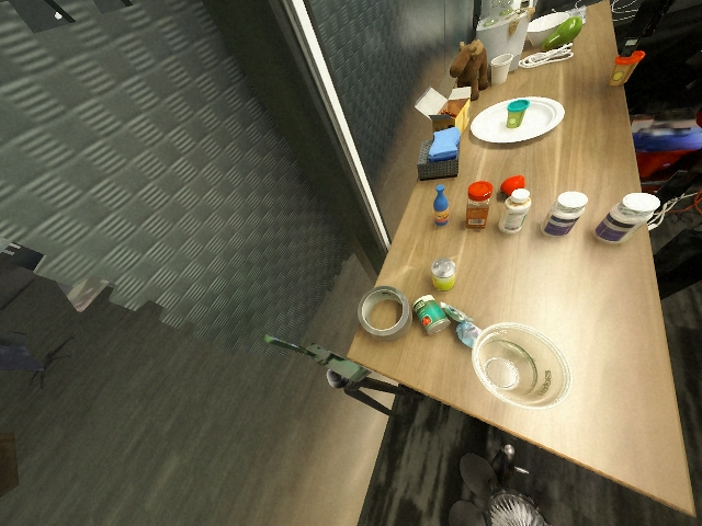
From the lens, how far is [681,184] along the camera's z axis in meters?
0.579

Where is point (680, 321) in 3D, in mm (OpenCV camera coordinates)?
(1598, 284, 1049)

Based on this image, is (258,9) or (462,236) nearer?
(258,9)

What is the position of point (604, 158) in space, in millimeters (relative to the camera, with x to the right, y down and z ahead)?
(572, -236, 487)

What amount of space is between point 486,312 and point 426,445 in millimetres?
1140

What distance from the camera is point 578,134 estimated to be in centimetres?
54.6

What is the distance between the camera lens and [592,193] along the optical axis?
456 millimetres

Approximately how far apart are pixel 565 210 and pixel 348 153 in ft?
1.302

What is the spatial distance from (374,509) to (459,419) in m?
0.611

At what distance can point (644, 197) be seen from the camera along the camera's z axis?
1.117 ft

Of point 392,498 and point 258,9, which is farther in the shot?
point 392,498

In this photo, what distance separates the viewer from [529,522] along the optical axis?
55.5cm

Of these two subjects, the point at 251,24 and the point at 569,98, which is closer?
the point at 251,24

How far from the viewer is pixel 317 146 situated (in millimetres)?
349

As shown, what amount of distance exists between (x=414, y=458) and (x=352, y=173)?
143.0 cm

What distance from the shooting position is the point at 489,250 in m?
0.470

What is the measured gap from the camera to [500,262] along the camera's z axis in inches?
17.65
